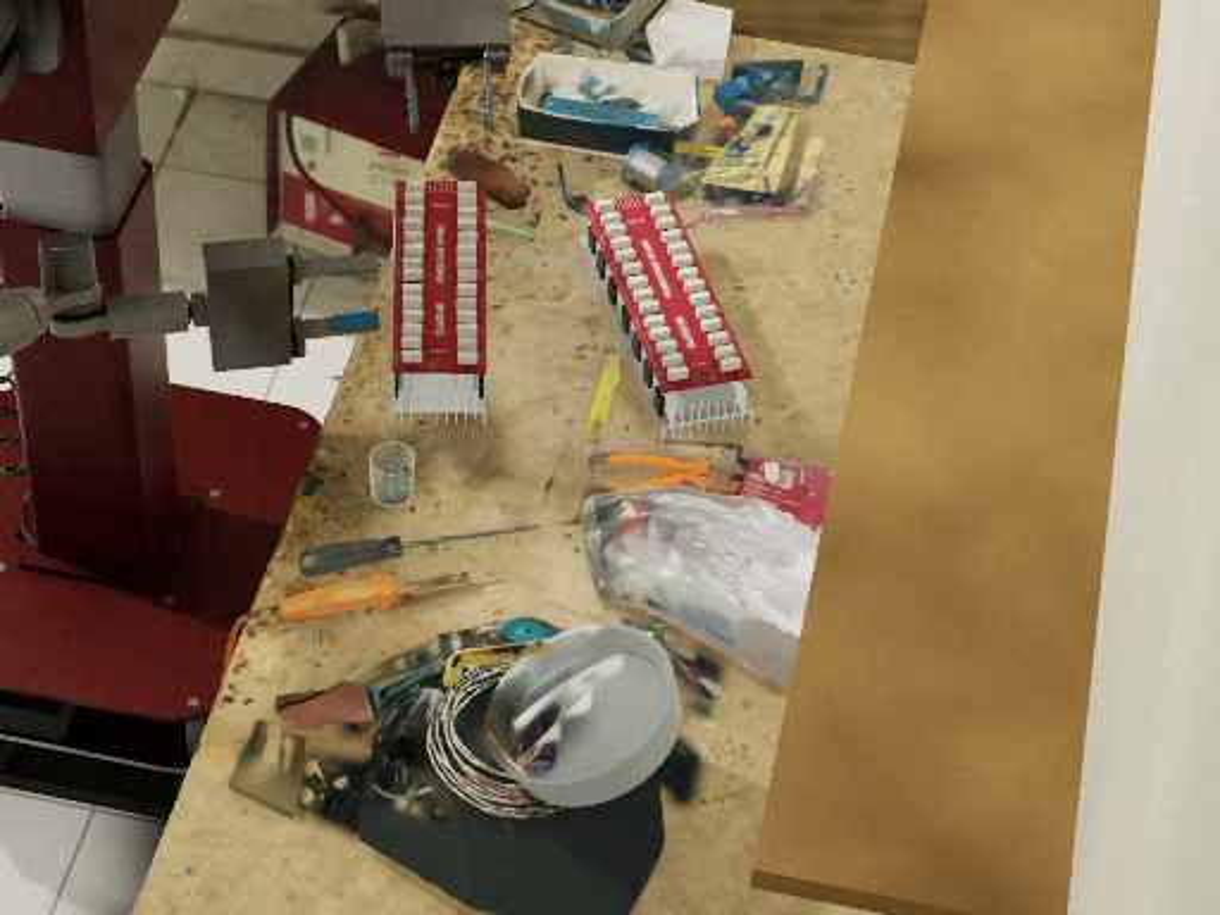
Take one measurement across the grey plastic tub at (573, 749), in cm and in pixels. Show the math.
Real span ≈ 18.3 cm
Edge pixels: (486, 735), (678, 697)
Span in the image = √((678 − 486)² + (735 − 697)²) = 196 px
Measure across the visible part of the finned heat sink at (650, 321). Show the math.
Real span ≈ 12.1 cm
Edge pixels: (615, 337), (714, 293)
Span in the image = √((714 − 615)² + (337 − 293)²) = 108 px
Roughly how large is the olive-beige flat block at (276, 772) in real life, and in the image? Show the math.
Real span ≈ 6.4 cm
Edge pixels: (236, 763), (302, 778)
Span in the image = √((302 − 236)² + (778 − 763)²) = 68 px
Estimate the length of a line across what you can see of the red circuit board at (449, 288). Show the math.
Real span ≈ 9.7 cm
Edge pixels: (393, 288), (485, 288)
Span in the image = 485 − 393 = 92 px
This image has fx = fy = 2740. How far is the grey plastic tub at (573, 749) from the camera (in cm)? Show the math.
Distance from the camera = focal length × real span / span in the image = 2740 × 18.3 / 196 = 255.8 cm
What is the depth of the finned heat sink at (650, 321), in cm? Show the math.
Distance from the camera = focal length × real span / span in the image = 2740 × 12.1 / 108 = 307.0 cm
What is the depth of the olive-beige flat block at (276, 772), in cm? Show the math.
Distance from the camera = focal length × real span / span in the image = 2740 × 6.4 / 68 = 257.9 cm
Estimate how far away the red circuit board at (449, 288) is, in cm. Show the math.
Distance from the camera = focal length × real span / span in the image = 2740 × 9.7 / 92 = 288.9 cm
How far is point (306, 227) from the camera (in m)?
4.097
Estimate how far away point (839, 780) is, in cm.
179.5
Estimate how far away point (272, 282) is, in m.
2.780
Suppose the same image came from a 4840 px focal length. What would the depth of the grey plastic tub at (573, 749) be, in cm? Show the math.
Distance from the camera = focal length × real span / span in the image = 4840 × 18.3 / 196 = 451.9 cm
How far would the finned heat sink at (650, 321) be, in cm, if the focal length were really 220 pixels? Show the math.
Distance from the camera = focal length × real span / span in the image = 220 × 12.1 / 108 = 24.6 cm
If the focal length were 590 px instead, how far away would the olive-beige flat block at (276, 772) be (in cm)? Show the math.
Distance from the camera = focal length × real span / span in the image = 590 × 6.4 / 68 = 55.5 cm
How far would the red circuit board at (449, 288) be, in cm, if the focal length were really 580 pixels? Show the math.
Distance from the camera = focal length × real span / span in the image = 580 × 9.7 / 92 = 61.2 cm
